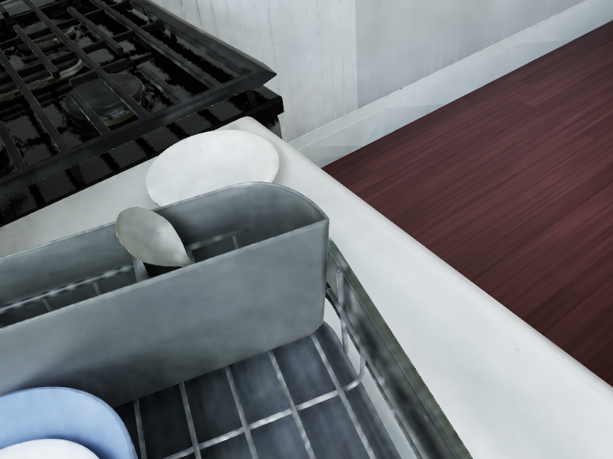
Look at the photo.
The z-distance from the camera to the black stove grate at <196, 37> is 75.7 centimeters.
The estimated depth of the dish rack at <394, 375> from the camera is 28.6 centimeters.
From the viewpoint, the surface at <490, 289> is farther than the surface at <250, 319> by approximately 125.0 centimeters.
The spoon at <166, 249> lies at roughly 29.7 centimeters from the camera.
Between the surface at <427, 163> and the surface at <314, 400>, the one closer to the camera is the surface at <314, 400>.
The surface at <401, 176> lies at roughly 195.2 centimeters from the camera.
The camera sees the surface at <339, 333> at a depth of 41.4 centimeters.
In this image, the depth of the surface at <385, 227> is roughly 49.2 centimeters.
